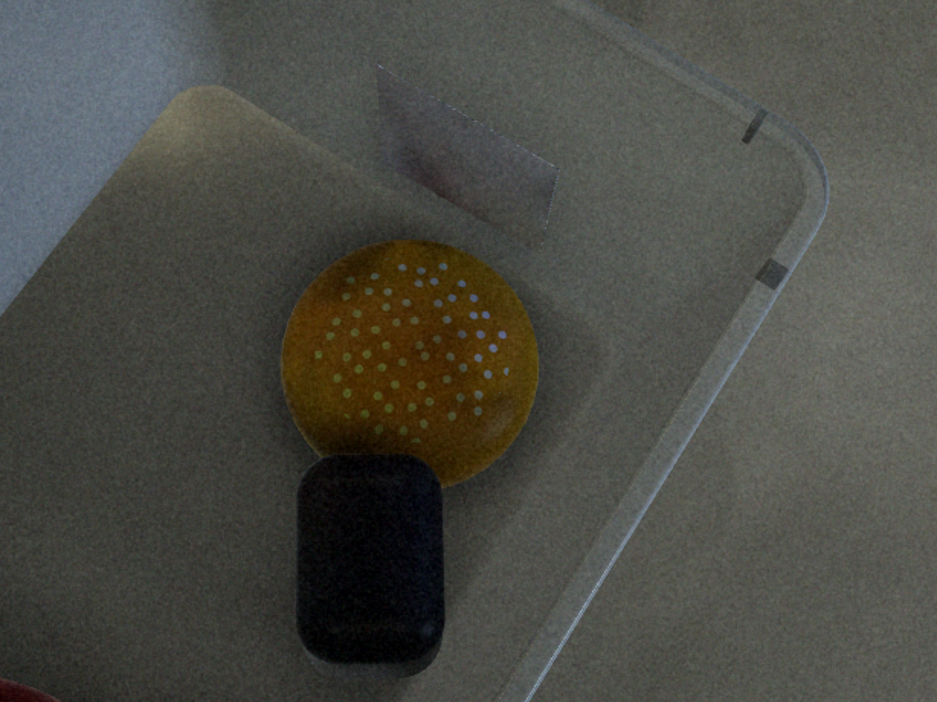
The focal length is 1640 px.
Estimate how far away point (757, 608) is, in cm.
44.8
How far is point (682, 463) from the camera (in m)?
0.457
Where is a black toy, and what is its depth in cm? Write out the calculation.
Location: (342, 591)
Opposite edges: (370, 453), (370, 679)
Size in pixels = 679 - 453 = 226 px
True size ~ 5.7 cm
Depth = focal length * true size / size in pixels = 1640 * 5.7 / 226 = 41.4 cm
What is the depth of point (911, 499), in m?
0.461
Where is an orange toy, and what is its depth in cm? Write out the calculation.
Location: (403, 354)
Opposite edges: (287, 326), (535, 389)
Size in pixels = sqrt((535 - 287)**2 + (389 - 326)**2) = 256 px
True size ~ 6.8 cm
Depth = focal length * true size / size in pixels = 1640 * 6.8 / 256 = 43.6 cm
